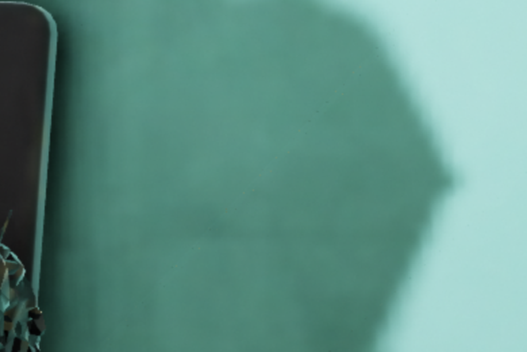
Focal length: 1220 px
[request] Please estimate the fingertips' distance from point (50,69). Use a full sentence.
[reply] Measured at the fingertips, my distance to point (50,69) is 43 millimeters.
